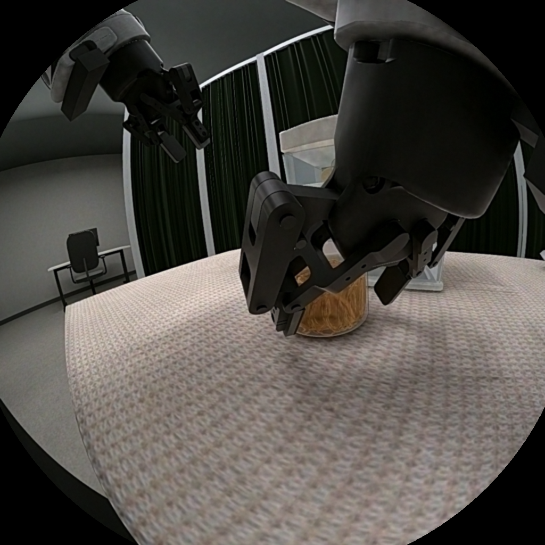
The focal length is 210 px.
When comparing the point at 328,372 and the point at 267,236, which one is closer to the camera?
the point at 267,236

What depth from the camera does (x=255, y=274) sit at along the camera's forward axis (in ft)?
0.25

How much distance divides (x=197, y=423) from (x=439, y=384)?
5.48 inches

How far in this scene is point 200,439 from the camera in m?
0.08

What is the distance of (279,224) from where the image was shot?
0.06 metres

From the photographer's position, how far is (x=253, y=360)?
140 mm

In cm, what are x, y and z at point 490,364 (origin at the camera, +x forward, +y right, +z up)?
(7.5, 14.8, -6.3)

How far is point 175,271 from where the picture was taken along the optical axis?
1.500 ft

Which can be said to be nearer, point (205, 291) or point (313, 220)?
point (313, 220)

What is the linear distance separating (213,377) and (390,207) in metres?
0.14

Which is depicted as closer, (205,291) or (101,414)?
(101,414)

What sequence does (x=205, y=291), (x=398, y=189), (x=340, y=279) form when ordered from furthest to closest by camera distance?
(x=205, y=291), (x=340, y=279), (x=398, y=189)

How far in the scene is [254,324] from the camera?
191 mm

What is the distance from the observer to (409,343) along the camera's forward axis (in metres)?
0.13

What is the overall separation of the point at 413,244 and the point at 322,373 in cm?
9.3

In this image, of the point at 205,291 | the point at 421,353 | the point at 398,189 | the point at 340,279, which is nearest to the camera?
the point at 398,189

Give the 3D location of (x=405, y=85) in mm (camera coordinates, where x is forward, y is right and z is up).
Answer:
(31, 35, 49)

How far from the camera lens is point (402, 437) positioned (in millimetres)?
62

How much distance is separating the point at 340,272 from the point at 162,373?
13.7cm

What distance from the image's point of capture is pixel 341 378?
11.1cm

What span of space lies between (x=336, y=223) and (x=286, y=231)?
2.1 centimetres

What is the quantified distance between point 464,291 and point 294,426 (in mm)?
255

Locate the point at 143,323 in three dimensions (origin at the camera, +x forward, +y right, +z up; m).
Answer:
(0.206, -0.148, -0.059)
